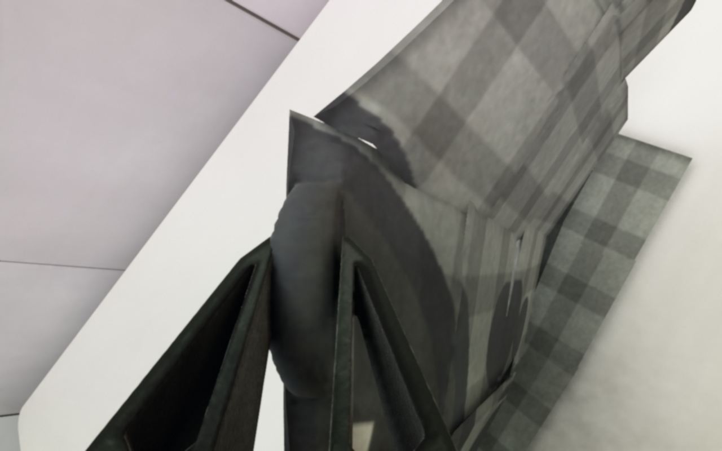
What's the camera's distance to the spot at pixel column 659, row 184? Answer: about 315 millimeters
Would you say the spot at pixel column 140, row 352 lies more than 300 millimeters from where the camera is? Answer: yes
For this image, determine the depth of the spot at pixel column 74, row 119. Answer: about 517 millimeters
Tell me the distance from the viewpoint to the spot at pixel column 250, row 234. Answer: about 567 millimeters
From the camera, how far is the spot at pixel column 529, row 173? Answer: about 188 millimeters
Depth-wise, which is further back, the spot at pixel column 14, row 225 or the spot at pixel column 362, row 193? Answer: the spot at pixel column 14, row 225
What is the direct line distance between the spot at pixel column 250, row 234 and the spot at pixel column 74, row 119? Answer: about 204 millimeters
